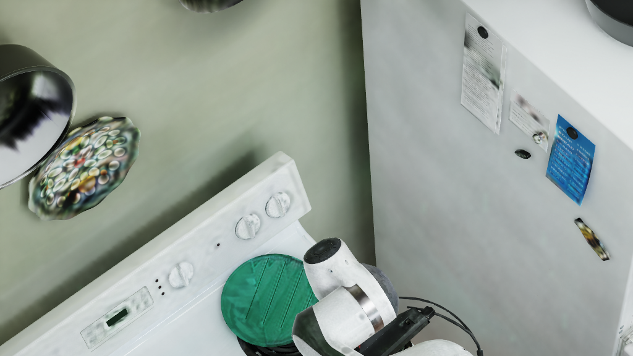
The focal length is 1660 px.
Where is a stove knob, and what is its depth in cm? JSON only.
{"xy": [177, 271], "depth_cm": 301.2}
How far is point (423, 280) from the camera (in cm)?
355.9
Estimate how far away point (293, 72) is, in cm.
311.7
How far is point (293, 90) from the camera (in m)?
3.161
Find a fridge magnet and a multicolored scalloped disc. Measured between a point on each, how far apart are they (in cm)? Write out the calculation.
Fridge magnet: pixel (591, 240), depth: about 274.1 cm
Multicolored scalloped disc: pixel (75, 182), depth: about 286.7 cm
Gap in the image plane: about 87.4 cm
Depth gap = 286.7 - 274.1 = 12.6 cm
Straight-line distance = sqrt(gap in the image plane^2 + depth gap^2) = sqrt(87.4^2 + 12.6^2) = 88.3 cm
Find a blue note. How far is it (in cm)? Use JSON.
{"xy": [567, 150], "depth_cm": 261.4}
